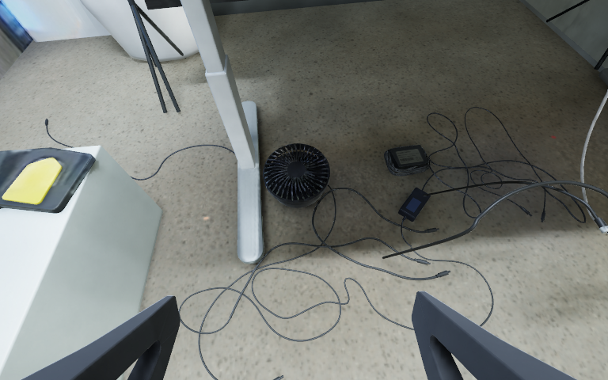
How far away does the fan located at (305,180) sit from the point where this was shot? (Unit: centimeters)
about 84.1 centimeters
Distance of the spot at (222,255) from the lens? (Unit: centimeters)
about 81.5 centimeters
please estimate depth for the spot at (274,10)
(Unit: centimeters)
about 160.8 centimeters
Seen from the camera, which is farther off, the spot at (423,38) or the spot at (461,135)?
the spot at (423,38)
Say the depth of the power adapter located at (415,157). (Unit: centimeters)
about 94.0 centimeters
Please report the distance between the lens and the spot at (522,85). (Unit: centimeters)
about 115.9 centimeters
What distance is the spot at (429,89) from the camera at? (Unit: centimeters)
about 117.4 centimeters
